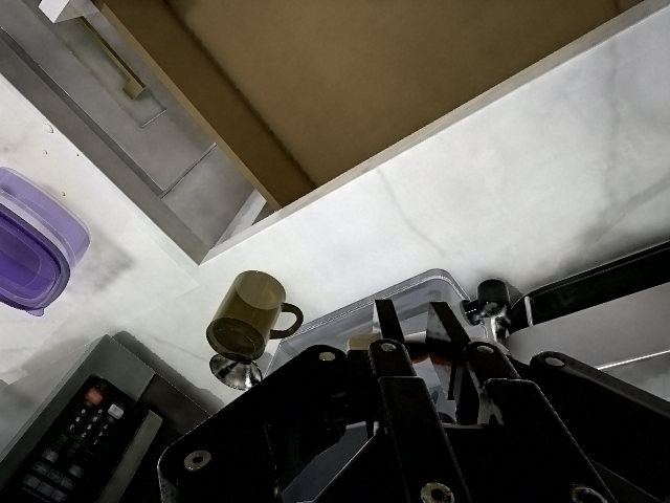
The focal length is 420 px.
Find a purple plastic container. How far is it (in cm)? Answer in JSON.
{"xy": [36, 214], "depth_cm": 47.0}
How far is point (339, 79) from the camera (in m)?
0.556
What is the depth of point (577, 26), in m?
0.470
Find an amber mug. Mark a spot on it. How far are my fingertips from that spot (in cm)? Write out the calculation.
Where the fingertips would meet: at (408, 323), depth ≈ 17.3 cm
Amber mug: at (247, 331), depth ≈ 45.4 cm
Ahead = object depth - fingertip depth = 45.4 - 17.3 = 28.1 cm
Right of the fingertips ≈ -12.6 cm
Down from the fingertips ≈ 5.7 cm
Total distance = sqrt(ahead^2 + right^2 + down^2) = sqrt(28.1^2 + (-12.6)^2 + 5.7^2) = 31.3 cm
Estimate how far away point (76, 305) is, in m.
0.644
